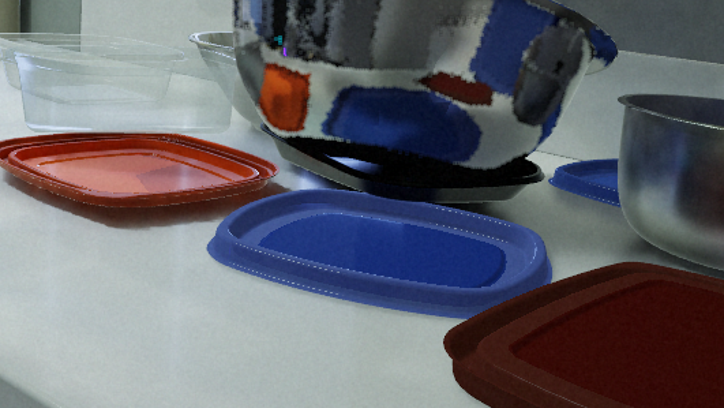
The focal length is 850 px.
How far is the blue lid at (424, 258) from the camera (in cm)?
46.2
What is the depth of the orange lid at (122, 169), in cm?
55.2
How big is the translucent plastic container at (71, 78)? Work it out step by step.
Actual span ≈ 16.6 cm
Edge pixels: (20, 89), (234, 89)
Apparent span = 234 - 20 = 214 px
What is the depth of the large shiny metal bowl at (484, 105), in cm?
53.9
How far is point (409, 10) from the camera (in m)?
0.472
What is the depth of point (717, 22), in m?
0.767
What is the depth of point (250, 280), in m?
0.427
